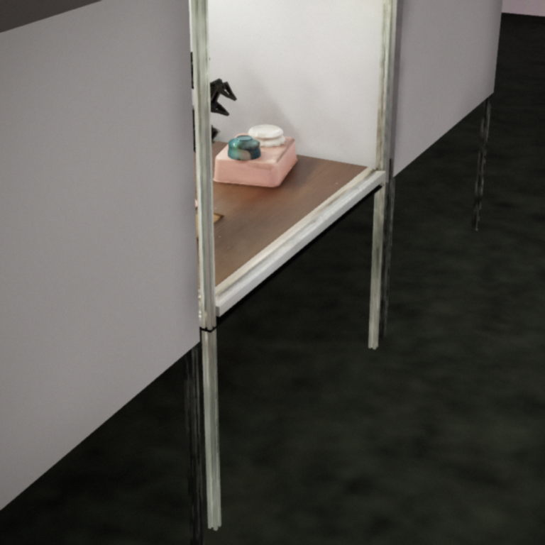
the spot at pixel (415, 317) depth from viewpoint:
4.26 m
which farther the spot at pixel (188, 541) vs the white round container at (267, 133):
The white round container at (267, 133)
farther from viewpoint the pink compartment box at (253, 174) vs the spot at pixel (393, 262):
The spot at pixel (393, 262)
distant one of the spot at pixel (41, 238), the spot at pixel (431, 71):
The spot at pixel (431, 71)
the spot at pixel (70, 57) depth value:
1.99 m
range the white round container at (267, 133) to the pink compartment box at (253, 174):
0.19 m
depth reading for the spot at pixel (339, 515):
3.13 m
